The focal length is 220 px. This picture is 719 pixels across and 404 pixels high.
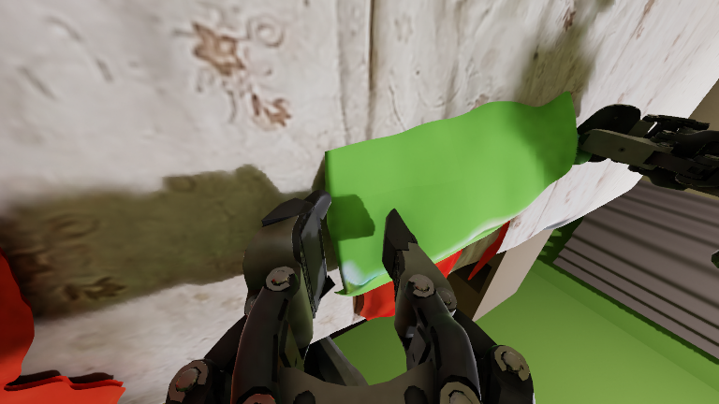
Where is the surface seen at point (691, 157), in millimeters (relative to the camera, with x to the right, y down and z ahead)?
(271, -36, 182)

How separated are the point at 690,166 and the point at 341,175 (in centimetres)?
27.3

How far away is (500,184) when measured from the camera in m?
0.169

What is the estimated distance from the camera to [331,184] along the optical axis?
0.403ft

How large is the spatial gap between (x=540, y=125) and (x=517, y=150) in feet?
0.172

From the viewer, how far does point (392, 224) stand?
113 millimetres

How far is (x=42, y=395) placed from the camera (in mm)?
95

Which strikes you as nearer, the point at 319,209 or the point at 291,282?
the point at 291,282

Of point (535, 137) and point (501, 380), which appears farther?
point (535, 137)

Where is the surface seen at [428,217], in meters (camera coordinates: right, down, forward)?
(0.045, 0.010, 0.144)

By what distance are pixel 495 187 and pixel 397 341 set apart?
6.186 ft

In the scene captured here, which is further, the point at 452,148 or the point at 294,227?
the point at 452,148

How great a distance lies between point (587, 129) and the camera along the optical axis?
0.237 meters

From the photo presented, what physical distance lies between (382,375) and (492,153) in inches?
71.16

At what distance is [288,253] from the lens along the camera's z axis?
78mm

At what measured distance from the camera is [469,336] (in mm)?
76

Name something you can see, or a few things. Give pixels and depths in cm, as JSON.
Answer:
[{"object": "thin red fabric strip", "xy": [500, 238], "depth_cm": 31.1}, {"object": "folded green fabric", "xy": [459, 185], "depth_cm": 15.0}]

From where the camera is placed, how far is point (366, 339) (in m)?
1.701
